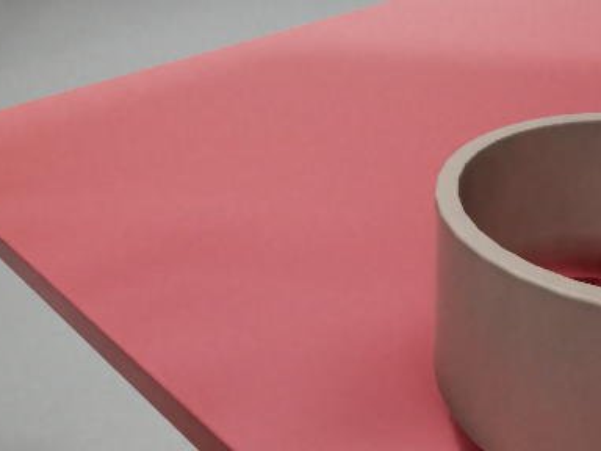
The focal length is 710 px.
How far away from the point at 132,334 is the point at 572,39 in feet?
1.018

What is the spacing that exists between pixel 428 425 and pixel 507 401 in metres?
0.026

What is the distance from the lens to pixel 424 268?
0.209m

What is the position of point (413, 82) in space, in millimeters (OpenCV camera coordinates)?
(57, -72, 351)

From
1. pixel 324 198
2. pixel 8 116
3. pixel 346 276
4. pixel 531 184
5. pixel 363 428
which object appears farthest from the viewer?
pixel 8 116

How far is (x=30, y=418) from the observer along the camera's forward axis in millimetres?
1252

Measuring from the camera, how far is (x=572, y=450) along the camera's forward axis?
0.422 ft

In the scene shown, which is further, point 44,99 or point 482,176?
point 44,99

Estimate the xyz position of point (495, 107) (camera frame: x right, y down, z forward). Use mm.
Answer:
(88, -53, 314)

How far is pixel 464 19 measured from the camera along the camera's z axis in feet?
1.462

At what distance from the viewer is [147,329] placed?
0.195 meters

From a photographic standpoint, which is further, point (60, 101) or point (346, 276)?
point (60, 101)

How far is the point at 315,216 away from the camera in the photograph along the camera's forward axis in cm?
24.1

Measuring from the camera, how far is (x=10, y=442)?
120.8 centimetres

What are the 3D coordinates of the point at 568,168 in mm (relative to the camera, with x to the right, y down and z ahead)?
(70, -15, 181)

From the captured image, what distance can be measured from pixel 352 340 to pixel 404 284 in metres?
0.029

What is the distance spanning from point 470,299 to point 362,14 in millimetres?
376

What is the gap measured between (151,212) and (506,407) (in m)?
0.157

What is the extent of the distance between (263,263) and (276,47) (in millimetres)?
236

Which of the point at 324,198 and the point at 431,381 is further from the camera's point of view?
the point at 324,198

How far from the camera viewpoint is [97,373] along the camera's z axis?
4.397ft

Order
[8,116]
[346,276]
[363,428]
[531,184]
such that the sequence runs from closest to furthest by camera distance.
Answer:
[363,428], [531,184], [346,276], [8,116]

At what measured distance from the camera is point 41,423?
123.9 cm
